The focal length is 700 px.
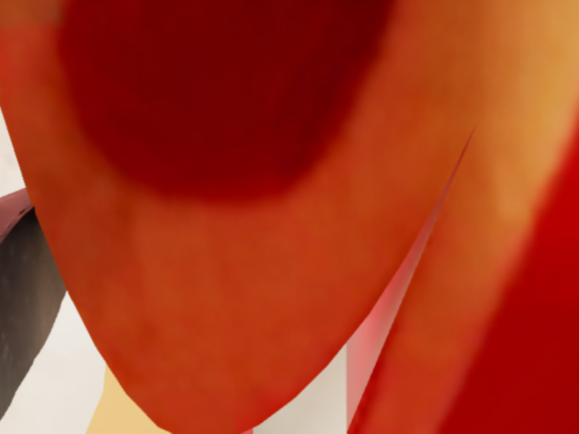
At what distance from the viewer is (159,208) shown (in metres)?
0.095

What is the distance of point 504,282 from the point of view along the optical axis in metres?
0.094

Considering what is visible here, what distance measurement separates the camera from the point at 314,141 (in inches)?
3.55

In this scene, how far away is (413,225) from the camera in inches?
3.65

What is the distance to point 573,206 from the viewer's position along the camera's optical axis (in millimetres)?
90

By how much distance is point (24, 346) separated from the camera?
3.69 inches

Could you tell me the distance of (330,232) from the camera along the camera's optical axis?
0.094 metres

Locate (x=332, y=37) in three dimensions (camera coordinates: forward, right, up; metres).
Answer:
(0.086, 0.005, 0.022)

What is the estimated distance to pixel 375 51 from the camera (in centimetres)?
8.6

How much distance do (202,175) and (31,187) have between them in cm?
2.4

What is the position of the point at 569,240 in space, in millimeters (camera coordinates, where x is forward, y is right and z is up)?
(92, 37, -3)

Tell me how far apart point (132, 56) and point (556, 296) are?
6.4 cm

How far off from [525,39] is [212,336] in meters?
0.058

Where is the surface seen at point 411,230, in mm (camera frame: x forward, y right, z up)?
(93, 16, -2)

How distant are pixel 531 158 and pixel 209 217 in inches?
1.68

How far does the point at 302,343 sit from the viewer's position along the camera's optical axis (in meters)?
0.100

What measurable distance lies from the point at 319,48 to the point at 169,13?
1.9cm
